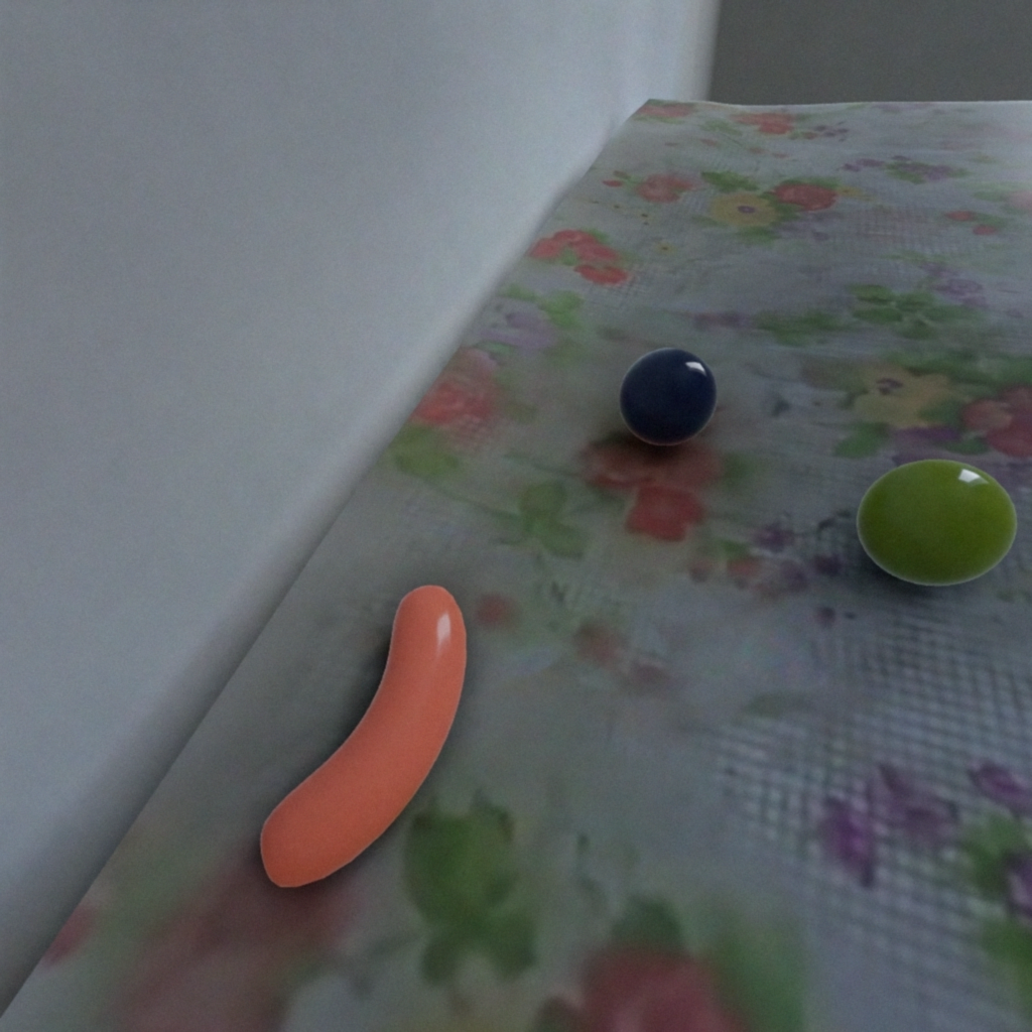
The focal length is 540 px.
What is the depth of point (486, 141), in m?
0.267
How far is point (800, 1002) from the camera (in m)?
0.097
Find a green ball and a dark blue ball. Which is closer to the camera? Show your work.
Green ball: pixel (976, 518), depth ≈ 12.4 cm
Dark blue ball: pixel (673, 381), depth ≈ 16.9 cm
Depths: 12.4 < 16.9
Answer: green ball
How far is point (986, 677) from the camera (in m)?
0.129
